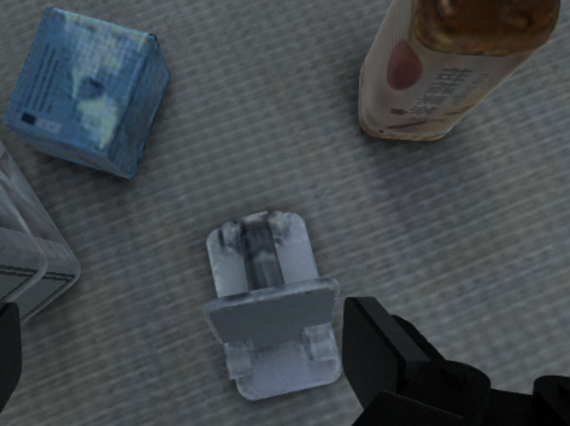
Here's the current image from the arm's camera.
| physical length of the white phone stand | 11.2 cm |
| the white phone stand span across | 6.4 cm |
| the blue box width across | 9.0 cm |
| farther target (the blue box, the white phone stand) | the blue box |
